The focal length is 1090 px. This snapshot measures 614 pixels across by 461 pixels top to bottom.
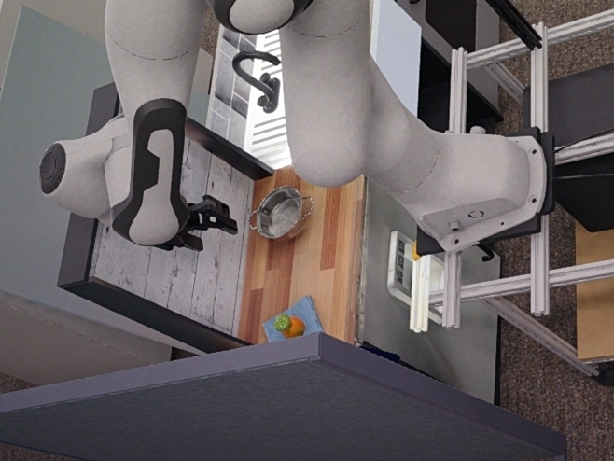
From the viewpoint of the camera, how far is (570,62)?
2.334m

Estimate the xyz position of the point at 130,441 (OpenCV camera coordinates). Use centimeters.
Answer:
(-31.9, 38.1, 197.7)

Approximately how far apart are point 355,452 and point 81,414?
0.524m

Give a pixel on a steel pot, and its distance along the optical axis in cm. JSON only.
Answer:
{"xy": [281, 216], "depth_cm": 192.2}

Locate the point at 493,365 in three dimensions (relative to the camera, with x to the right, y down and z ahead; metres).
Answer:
(0.362, 0.262, 2.119)

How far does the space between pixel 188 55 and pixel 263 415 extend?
0.721 meters

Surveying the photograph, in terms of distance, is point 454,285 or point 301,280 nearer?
point 454,285

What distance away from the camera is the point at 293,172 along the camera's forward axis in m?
1.947

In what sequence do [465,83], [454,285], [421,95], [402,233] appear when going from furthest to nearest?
[421,95]
[402,233]
[465,83]
[454,285]

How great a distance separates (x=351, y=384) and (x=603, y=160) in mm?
535

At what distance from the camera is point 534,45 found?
171.8 centimetres

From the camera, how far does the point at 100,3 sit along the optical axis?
2.697m

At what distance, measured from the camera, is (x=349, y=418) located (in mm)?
1758

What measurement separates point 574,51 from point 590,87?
0.633 meters

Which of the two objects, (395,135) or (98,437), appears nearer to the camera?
(395,135)

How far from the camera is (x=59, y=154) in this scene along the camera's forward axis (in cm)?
142.4

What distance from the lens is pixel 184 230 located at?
1616 millimetres

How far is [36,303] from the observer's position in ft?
7.755
